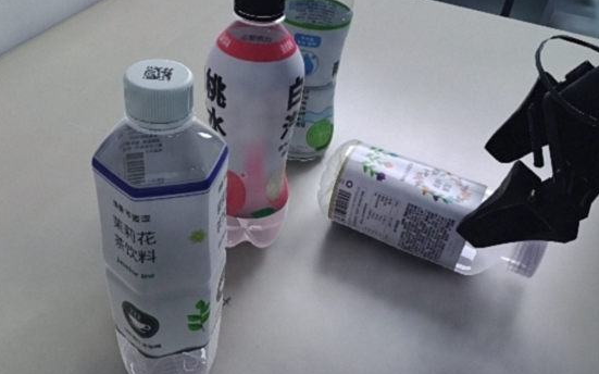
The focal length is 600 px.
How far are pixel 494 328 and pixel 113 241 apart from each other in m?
0.29

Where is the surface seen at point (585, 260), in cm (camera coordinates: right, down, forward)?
(24.4, 6.3, 51.3)

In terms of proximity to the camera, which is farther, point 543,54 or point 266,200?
point 543,54

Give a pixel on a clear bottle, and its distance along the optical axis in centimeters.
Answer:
(146, 195), 26.3 centimeters

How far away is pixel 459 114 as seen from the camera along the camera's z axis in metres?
0.69

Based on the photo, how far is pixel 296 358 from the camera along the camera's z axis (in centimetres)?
40.2

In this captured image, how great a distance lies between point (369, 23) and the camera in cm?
86.6

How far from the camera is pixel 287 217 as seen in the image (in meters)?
0.51

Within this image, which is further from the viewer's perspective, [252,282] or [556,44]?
[556,44]

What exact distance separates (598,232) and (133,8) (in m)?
0.64

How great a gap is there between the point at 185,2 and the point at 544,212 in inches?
25.83

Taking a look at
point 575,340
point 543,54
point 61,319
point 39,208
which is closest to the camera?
point 61,319

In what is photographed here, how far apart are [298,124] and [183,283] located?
0.906ft

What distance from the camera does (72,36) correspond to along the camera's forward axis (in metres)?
0.73

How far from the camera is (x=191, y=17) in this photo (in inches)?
32.15

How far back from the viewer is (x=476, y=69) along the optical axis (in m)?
0.79

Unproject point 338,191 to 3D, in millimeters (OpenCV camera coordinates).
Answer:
(31, 4, 477)

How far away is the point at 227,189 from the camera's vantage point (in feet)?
1.42
